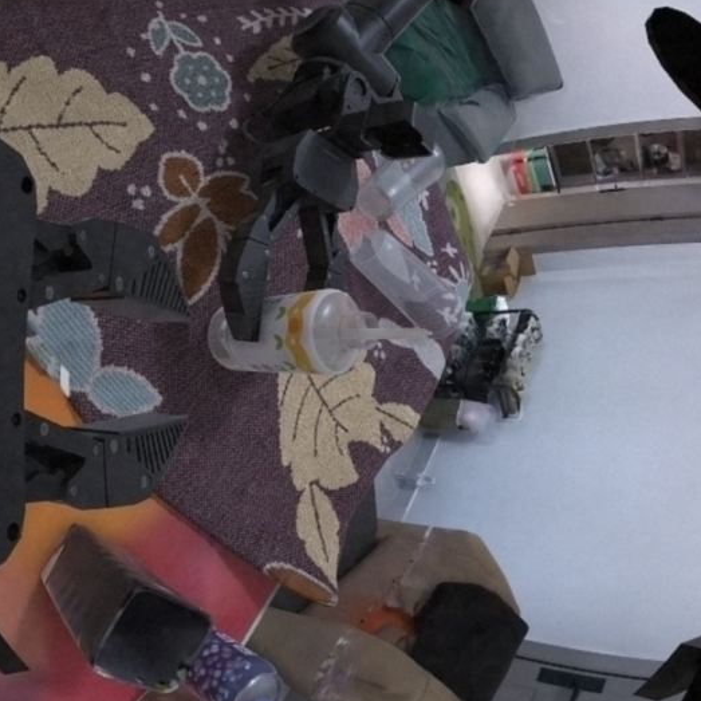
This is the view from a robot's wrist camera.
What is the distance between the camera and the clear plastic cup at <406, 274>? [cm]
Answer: I'd say 53.9 centimetres.
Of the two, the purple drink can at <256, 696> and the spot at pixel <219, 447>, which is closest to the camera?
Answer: The closer one is the purple drink can at <256, 696>.
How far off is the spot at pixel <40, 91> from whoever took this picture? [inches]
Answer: It's 9.2 inches away.
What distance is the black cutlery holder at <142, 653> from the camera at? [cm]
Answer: It's about 22.0 centimetres away.
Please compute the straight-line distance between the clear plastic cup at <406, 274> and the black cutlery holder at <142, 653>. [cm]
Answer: Around 48.7 centimetres.
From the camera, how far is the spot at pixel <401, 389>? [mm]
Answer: About 600 millimetres.
